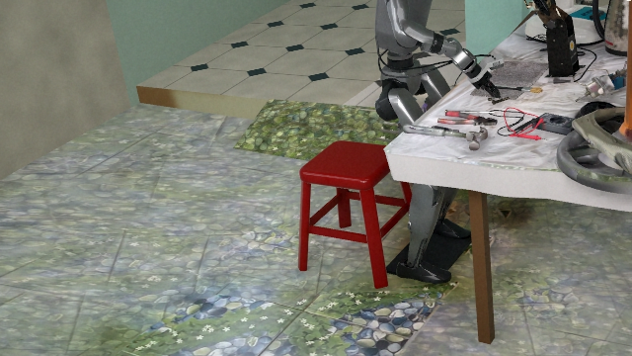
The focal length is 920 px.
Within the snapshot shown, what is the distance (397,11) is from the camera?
9.087ft

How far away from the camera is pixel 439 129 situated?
2696mm

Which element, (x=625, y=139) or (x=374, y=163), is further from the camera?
(x=374, y=163)

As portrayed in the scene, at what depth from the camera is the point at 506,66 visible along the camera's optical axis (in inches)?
123.89

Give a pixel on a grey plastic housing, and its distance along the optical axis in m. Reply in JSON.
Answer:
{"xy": [609, 147], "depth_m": 2.344}

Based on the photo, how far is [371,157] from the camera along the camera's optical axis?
10.730 feet

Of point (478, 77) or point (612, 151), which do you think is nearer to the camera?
point (612, 151)

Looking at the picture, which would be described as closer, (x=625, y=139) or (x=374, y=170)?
(x=625, y=139)

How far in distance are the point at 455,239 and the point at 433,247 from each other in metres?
0.098

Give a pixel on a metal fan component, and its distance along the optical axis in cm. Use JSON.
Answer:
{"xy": [601, 88], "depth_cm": 277.0}

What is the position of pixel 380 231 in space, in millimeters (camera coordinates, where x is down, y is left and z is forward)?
(190, -228, 3228)

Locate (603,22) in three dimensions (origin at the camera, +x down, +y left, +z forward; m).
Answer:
(-0.552, -1.021, 3.252)

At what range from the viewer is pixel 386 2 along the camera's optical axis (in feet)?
9.217

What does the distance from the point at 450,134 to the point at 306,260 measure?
3.058 feet

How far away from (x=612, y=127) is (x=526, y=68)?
639mm

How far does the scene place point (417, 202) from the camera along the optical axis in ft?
10.230

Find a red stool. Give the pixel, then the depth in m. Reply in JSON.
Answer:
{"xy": [344, 174], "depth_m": 3.171}

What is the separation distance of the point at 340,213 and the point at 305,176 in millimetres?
414

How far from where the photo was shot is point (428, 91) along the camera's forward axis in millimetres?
3197

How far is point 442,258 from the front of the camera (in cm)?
334.6

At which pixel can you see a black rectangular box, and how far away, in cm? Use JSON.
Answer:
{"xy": [560, 36], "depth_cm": 293.4}
